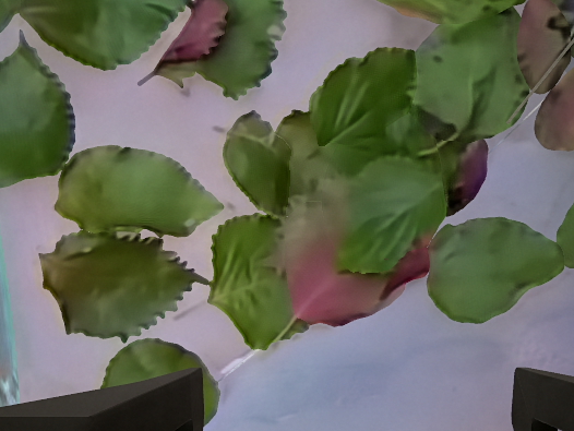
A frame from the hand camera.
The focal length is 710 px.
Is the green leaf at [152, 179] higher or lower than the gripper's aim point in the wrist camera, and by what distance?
up: 1.0 cm
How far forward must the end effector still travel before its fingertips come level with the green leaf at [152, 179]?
20.6 cm
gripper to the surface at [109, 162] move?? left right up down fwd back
left: 11.8 cm, up: 1.7 cm and forward: 22.0 cm
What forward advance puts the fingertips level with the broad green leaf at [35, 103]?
22.0 cm
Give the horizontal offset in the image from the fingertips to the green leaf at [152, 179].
left: 9.3 cm
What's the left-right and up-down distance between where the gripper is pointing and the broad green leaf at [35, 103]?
left: 15.5 cm and up: 4.8 cm
